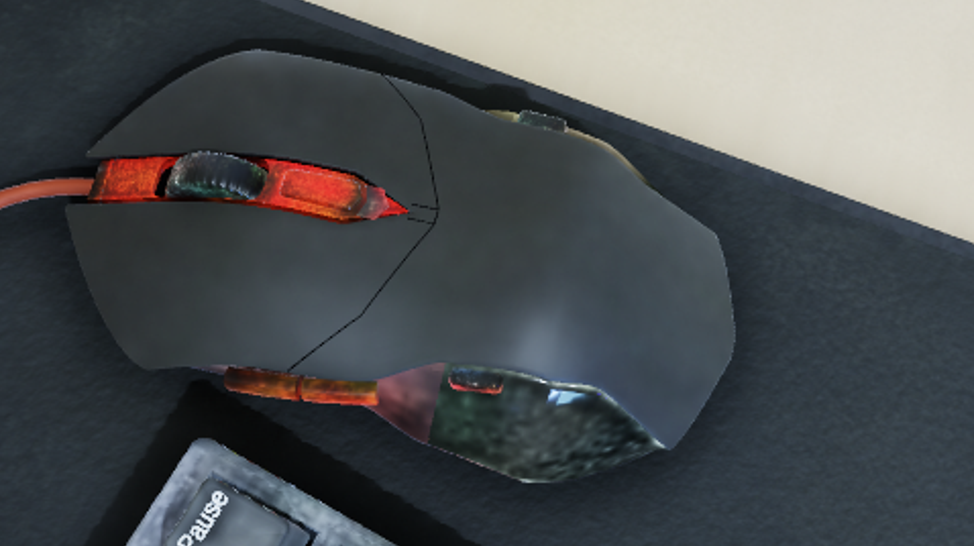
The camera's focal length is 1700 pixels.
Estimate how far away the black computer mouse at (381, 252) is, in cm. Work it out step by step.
Physical span ≈ 11.9 cm
Edges: (98, 167), (731, 357)
Span in pixels = sqrt((731 - 98)^2 + (357 - 167)^2) = 661 px
Depth = focal length * physical span / span in pixels = 1700 * 11.9 / 661 = 30.6 cm
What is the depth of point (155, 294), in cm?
29.2
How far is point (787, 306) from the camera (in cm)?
32.9
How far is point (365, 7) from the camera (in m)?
0.35
